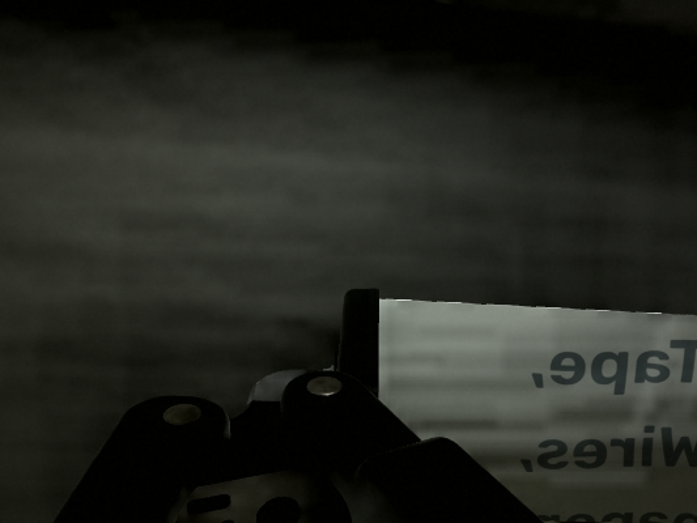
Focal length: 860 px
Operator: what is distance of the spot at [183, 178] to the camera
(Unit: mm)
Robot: Approximately 195 mm.
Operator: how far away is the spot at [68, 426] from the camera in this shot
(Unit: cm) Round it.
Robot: Close to 19 cm.
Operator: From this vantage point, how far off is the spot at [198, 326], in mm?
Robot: About 198 mm from the camera.
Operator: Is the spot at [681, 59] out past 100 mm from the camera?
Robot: yes
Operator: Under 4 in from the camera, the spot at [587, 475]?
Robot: no
